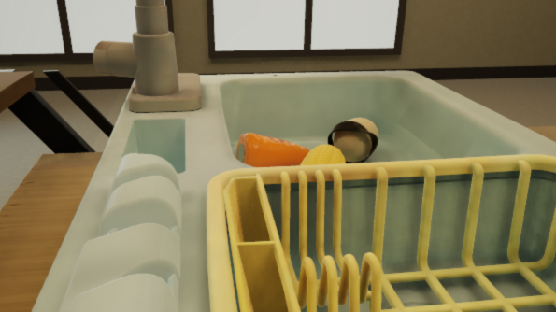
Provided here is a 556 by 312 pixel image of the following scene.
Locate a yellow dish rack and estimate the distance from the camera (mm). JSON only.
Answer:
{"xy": [259, 280], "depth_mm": 177}

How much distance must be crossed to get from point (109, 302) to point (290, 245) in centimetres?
13.4

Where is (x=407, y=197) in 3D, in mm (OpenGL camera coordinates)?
(66, -21, -249)

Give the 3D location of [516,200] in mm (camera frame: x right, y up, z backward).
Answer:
(121, -23, -251)

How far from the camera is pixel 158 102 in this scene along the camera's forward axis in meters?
0.34

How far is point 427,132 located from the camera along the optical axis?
0.39 m

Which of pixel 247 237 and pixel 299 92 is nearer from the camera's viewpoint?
pixel 247 237

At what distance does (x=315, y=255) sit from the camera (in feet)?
0.82

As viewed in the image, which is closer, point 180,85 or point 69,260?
point 69,260

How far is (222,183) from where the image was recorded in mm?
218

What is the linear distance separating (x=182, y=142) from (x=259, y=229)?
0.12 meters

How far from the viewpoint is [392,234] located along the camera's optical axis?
25.4cm

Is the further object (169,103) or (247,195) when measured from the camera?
(169,103)

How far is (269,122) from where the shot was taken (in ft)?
1.48

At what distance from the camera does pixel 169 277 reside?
154 millimetres

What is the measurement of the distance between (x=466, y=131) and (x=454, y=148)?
18 millimetres

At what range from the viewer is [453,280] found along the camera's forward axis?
25.3 centimetres

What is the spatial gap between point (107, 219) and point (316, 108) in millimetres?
310
